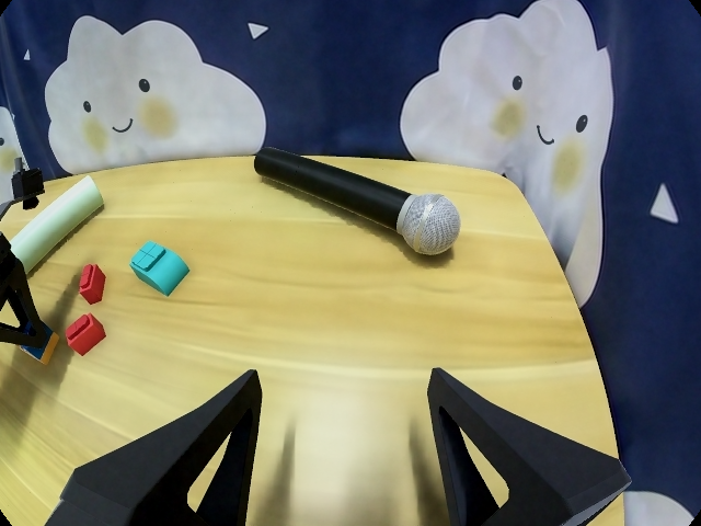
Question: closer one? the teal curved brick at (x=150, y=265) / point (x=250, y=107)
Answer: teal curved brick at (x=150, y=265)

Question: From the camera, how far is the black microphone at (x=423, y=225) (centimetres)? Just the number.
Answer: 21.4

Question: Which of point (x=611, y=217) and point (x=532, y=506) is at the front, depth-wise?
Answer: point (x=532, y=506)

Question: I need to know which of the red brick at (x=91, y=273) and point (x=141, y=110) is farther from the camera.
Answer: point (x=141, y=110)

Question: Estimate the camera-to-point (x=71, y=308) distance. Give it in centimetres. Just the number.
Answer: 19.4

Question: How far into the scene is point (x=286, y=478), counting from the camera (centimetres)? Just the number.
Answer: 13.2

